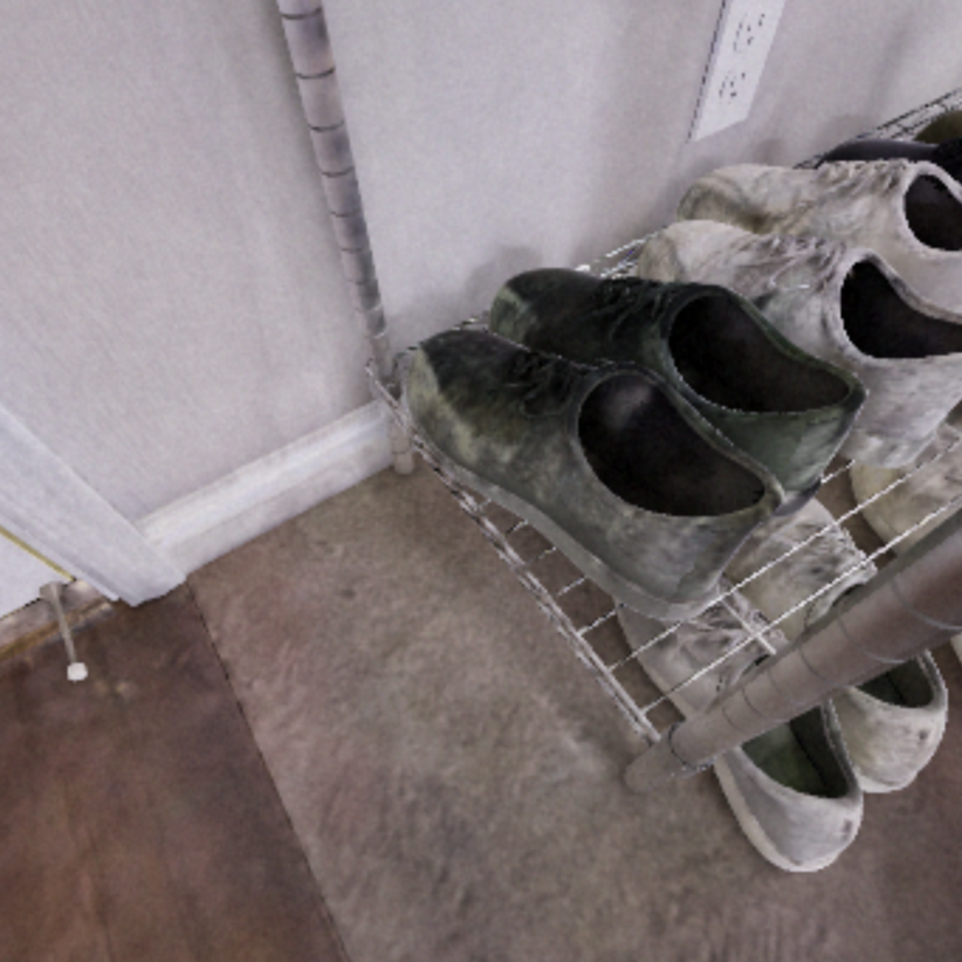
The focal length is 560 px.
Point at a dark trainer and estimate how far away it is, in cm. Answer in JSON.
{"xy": [664, 526], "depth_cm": 30.5}
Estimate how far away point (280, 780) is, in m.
0.472
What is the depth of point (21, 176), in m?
0.301
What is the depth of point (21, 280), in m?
0.334
